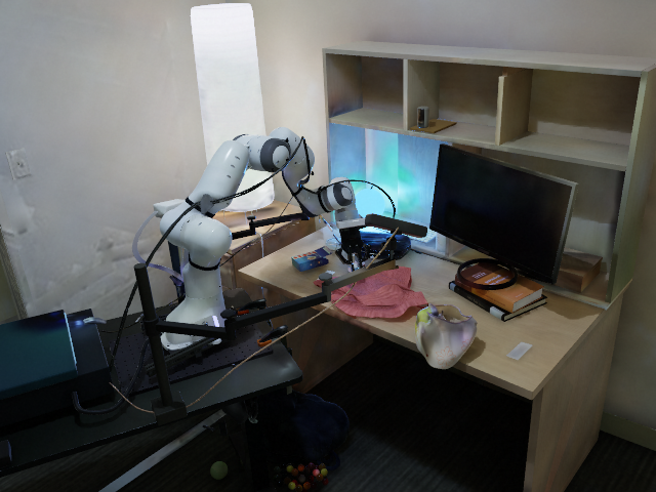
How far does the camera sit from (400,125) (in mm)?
2431

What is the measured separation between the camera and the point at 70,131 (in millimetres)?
2685

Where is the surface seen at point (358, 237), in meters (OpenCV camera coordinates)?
(0.110, -0.032, 2.258)

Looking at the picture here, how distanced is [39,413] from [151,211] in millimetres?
1584

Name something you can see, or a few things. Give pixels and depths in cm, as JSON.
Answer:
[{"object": "pearly white container", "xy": [456, 336], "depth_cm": 181.5}, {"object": "brown rectangular slab", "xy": [438, 127], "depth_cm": 233.8}]

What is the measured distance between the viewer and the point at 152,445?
2643 millimetres

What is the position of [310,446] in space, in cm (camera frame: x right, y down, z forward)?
(-7.1, 78.9, 244.3)

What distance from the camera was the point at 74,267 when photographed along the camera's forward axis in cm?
285.9

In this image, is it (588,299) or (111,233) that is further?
(111,233)

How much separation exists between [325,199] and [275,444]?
1034 mm

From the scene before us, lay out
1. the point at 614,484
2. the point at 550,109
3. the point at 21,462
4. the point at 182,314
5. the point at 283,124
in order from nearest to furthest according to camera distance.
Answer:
the point at 21,462 < the point at 182,314 < the point at 550,109 < the point at 614,484 < the point at 283,124

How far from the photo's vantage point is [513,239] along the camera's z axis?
6.591 feet

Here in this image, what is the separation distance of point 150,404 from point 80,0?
1.779 meters

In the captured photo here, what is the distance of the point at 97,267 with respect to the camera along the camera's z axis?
295.2 centimetres

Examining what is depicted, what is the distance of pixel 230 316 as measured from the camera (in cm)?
145.8

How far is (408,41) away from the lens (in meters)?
2.503

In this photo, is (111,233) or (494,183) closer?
(494,183)

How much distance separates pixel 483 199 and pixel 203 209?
0.931 m
